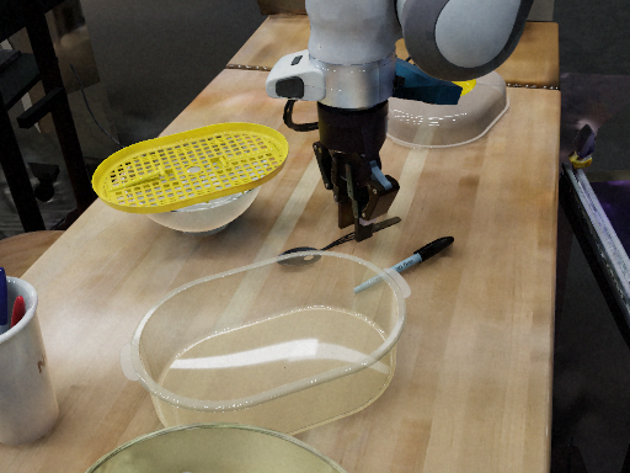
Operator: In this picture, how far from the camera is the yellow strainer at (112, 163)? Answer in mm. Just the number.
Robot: 871
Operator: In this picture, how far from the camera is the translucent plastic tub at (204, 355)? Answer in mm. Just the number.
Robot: 706
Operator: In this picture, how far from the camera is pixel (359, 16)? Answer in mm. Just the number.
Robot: 654
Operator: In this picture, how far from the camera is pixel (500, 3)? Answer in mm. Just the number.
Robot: 575
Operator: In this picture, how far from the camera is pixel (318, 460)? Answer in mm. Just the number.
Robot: 527
